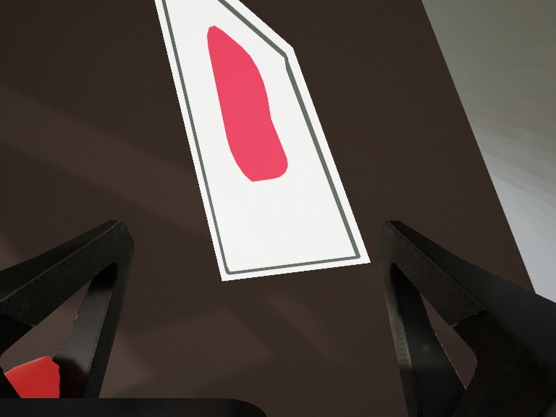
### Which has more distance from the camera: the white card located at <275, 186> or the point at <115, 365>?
the point at <115, 365>

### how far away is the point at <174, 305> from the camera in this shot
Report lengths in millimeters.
155 millimetres

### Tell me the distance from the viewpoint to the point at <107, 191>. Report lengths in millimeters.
139 millimetres

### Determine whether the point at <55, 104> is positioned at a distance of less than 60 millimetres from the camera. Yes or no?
no

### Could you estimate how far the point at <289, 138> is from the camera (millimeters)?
128 millimetres

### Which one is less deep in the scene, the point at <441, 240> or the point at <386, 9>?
the point at <386, 9>

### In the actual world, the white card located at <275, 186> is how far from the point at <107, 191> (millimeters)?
59 millimetres

